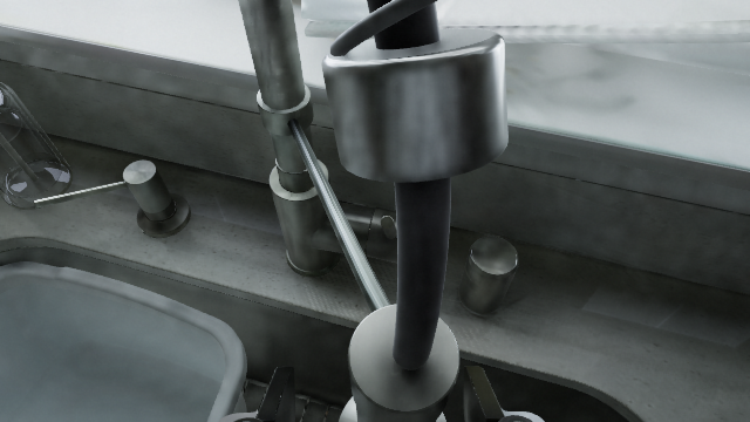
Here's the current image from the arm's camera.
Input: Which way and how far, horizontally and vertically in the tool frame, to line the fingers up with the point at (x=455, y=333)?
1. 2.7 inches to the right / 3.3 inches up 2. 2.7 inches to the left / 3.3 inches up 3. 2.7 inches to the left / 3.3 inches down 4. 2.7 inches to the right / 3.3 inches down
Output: 4
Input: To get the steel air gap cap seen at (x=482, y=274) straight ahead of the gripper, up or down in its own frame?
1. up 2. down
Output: 2
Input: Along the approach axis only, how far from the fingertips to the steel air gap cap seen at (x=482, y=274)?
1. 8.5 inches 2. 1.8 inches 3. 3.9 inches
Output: 1
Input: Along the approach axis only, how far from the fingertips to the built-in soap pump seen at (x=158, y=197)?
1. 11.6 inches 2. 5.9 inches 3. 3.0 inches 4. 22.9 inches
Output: 1
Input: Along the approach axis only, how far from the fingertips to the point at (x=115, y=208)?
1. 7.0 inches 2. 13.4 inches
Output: 2
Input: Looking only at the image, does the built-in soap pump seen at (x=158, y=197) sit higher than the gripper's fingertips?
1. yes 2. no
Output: 1
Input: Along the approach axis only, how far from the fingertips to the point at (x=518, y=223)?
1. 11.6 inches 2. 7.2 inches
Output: 1
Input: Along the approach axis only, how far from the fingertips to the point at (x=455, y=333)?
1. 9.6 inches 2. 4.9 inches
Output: 1
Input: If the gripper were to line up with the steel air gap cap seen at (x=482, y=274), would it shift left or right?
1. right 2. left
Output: 1
